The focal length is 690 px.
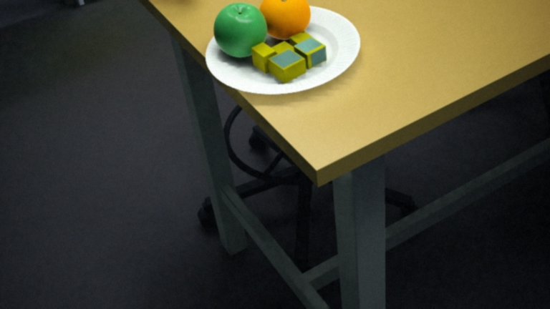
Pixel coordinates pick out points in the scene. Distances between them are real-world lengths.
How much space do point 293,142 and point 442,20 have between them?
0.34 meters

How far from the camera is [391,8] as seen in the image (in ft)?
3.54

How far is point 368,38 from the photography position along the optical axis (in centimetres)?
102.6

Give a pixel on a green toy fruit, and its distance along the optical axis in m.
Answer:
(246, 26), 0.966 m

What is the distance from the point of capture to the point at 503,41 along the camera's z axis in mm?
983

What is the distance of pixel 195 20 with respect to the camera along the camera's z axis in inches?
44.01

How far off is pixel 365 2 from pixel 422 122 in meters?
0.30

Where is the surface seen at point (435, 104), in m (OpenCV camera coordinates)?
(0.208, -0.065, 0.897)

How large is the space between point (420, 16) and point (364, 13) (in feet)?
0.28

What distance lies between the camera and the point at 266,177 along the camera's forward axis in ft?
6.00

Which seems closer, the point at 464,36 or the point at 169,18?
the point at 464,36

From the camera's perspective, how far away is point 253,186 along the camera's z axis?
2.07 metres

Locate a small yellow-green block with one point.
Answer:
[260,50]

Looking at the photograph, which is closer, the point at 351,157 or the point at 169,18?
the point at 351,157

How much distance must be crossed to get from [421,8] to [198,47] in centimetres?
35.1

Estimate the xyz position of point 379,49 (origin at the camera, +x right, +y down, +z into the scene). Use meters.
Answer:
(0.151, -0.152, 1.001)

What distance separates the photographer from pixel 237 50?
3.224 feet

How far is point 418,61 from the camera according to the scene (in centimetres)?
97.0

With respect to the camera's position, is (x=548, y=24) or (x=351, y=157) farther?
(x=548, y=24)
